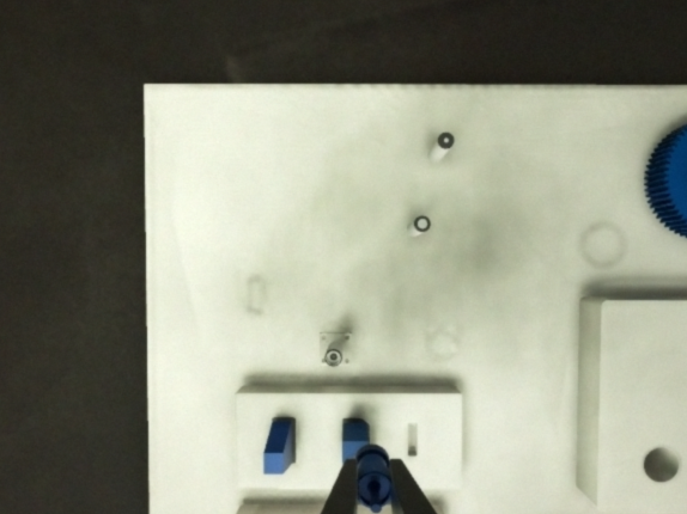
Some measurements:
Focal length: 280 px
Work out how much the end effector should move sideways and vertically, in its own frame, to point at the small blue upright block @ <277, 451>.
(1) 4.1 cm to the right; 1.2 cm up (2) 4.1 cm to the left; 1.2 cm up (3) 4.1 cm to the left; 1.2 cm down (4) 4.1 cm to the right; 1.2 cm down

(3)

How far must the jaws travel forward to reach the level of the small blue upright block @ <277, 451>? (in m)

0.021 m

